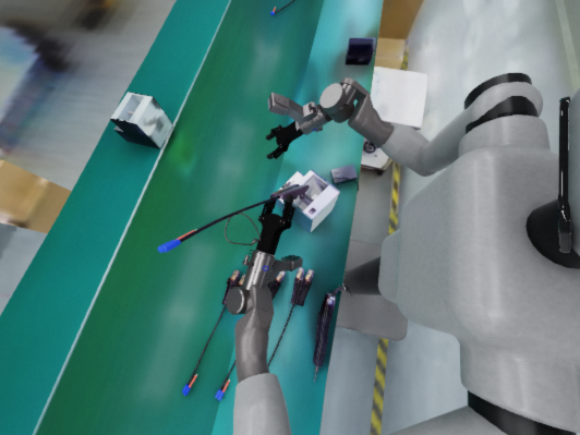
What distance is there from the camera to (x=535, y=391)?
0.224m

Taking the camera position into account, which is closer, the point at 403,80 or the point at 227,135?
the point at 227,135

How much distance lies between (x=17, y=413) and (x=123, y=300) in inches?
16.77

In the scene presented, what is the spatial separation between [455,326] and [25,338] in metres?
1.206

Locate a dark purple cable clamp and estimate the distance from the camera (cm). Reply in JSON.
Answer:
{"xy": [298, 189], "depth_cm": 55.3}

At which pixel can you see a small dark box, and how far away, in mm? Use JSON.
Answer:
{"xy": [358, 56], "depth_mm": 990}

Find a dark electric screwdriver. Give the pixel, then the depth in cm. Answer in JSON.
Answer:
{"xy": [321, 347], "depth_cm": 61.7}

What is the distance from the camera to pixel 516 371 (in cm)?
23.6

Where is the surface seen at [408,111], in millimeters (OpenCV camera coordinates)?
(656, -590, 1278)

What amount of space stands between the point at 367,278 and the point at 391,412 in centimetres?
102.0

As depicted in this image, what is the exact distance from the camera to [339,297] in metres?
0.693

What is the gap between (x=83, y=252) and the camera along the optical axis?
766 mm

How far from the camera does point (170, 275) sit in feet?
2.404

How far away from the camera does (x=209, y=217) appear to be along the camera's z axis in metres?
0.802

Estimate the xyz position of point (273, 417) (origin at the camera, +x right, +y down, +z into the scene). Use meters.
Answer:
(-0.027, 0.295, 0.306)

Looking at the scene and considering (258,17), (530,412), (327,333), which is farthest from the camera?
(258,17)

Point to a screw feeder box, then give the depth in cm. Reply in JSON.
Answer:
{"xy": [131, 122], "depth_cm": 76.3}

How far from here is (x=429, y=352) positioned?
1.278m

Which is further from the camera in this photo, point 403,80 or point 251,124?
point 403,80

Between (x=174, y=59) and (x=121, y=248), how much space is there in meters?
0.972

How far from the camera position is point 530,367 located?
0.762 feet
